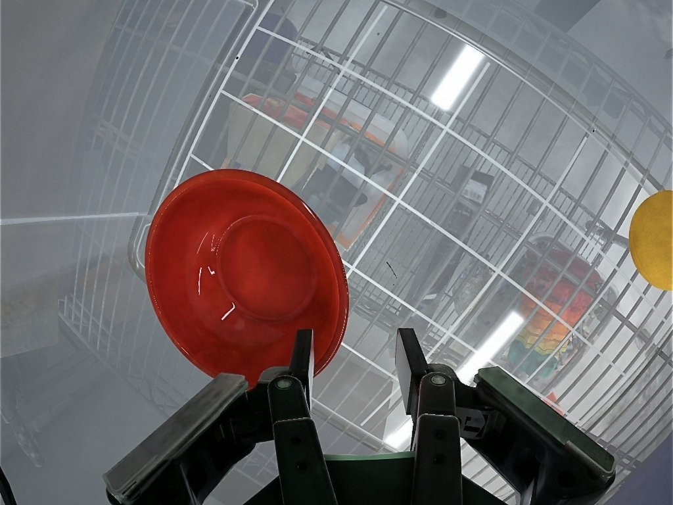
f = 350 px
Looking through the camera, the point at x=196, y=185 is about 8.4 in away.
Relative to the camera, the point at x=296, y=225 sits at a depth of 9.8 in.
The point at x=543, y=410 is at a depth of 3.4 in.
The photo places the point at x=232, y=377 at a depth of 4.2 in.
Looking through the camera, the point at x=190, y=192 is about 8.7 in away.
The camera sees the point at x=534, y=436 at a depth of 3.2 in.
